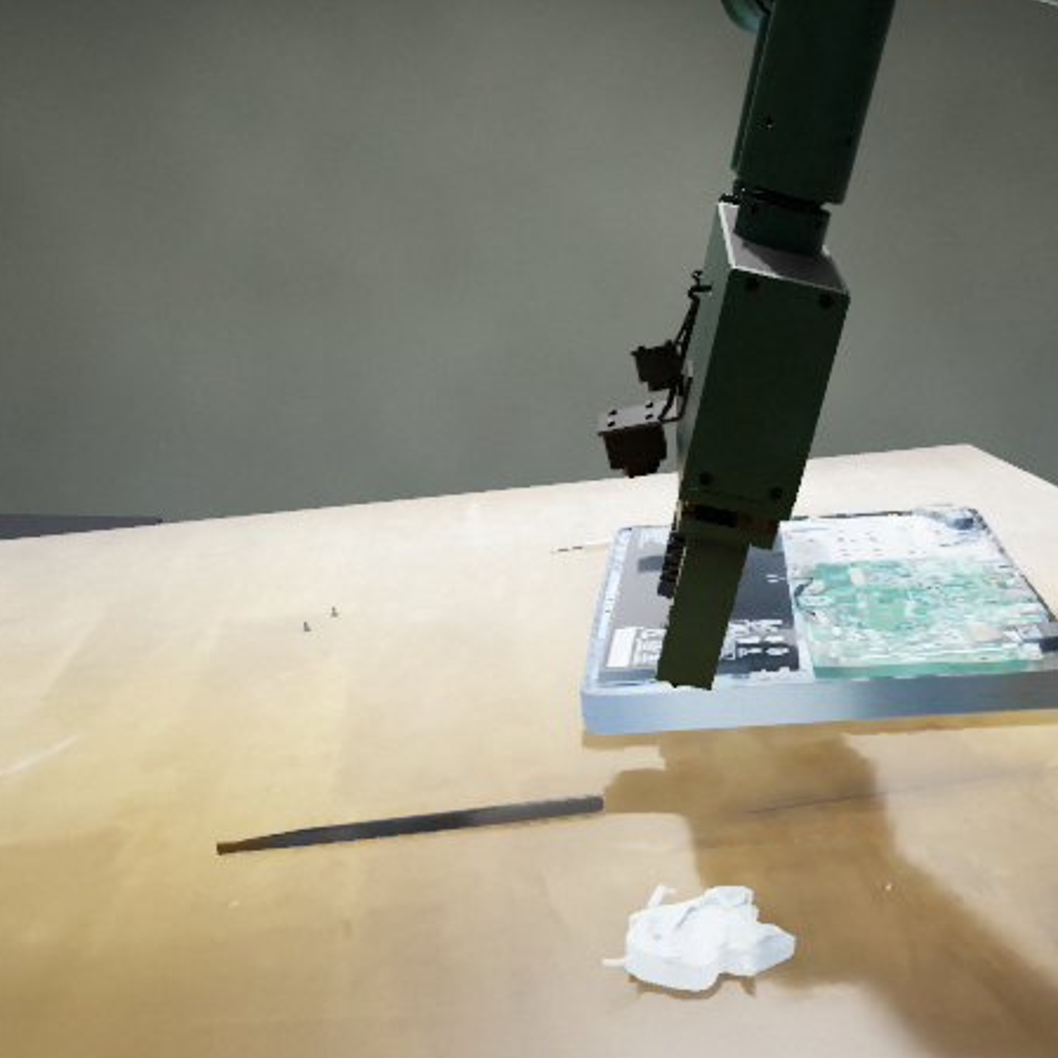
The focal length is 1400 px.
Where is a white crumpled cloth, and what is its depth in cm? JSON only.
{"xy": [703, 941], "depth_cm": 42.3}
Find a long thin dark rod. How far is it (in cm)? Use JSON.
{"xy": [455, 816], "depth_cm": 52.3}
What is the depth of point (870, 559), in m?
0.776
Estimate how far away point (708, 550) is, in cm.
56.0
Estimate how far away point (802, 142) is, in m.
0.517
